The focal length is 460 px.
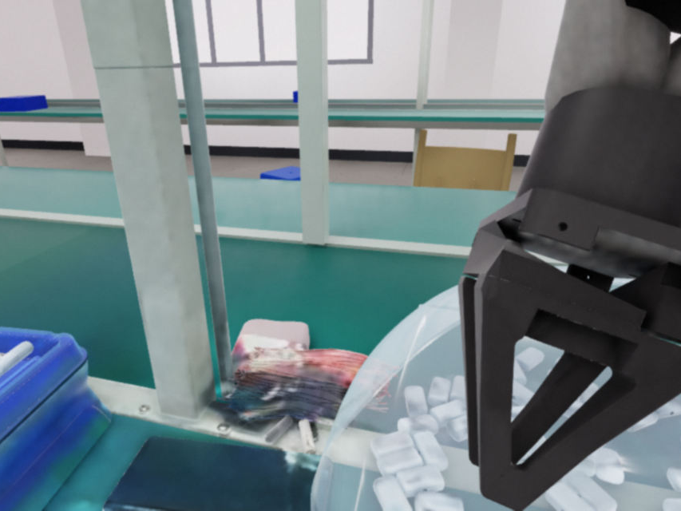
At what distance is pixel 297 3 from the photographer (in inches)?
26.45

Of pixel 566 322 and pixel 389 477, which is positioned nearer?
pixel 566 322

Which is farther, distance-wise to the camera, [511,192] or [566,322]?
[511,192]

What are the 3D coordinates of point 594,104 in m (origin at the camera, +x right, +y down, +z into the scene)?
(0.085, -0.051, 0.159)

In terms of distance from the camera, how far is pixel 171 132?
0.334 m

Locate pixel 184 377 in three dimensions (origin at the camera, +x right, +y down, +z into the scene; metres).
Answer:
(-0.139, 0.108, 0.396)

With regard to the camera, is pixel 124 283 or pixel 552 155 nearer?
pixel 552 155

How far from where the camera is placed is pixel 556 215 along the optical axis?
13.1 centimetres

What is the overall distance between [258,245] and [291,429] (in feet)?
1.544

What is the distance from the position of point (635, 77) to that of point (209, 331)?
19.91 inches

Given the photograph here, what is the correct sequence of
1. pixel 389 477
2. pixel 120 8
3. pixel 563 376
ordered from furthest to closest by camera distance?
pixel 389 477, pixel 120 8, pixel 563 376

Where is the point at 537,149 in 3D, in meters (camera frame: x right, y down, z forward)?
(0.074, -0.040, 0.177)

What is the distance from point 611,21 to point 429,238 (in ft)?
2.291

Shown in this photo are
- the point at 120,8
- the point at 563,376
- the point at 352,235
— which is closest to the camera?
the point at 563,376

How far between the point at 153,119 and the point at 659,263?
0.299m

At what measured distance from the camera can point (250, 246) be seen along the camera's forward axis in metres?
0.826

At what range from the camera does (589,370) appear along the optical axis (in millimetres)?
190

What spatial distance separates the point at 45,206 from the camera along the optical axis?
3.424ft

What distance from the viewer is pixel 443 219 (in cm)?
94.9

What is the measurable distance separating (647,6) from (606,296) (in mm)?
92

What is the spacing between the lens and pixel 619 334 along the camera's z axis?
0.464ft

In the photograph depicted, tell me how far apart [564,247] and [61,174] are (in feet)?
5.008

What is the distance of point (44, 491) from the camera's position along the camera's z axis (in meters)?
0.334
